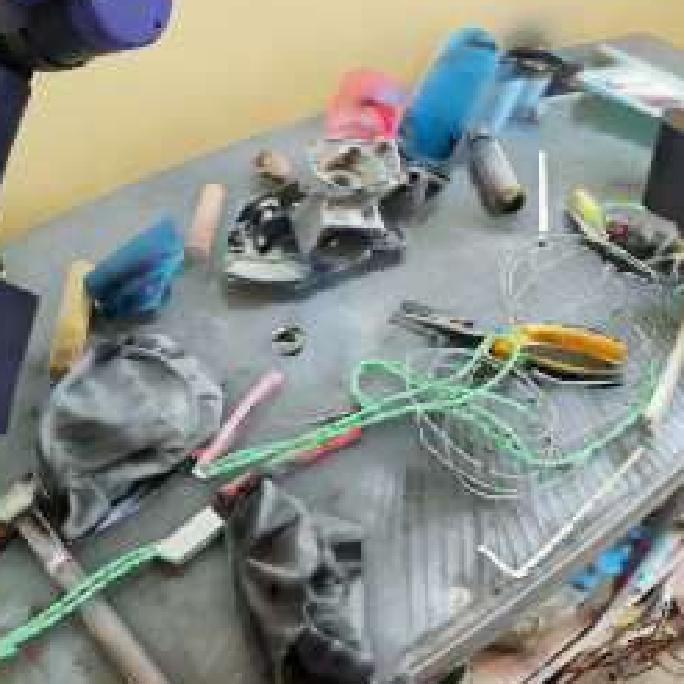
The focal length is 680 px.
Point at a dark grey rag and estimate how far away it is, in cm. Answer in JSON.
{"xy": [276, 546], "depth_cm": 42.8}
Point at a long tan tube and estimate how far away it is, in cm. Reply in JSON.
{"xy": [679, 360], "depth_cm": 51.7}
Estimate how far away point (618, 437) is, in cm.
50.6
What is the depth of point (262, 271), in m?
0.602
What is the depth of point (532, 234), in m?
0.676
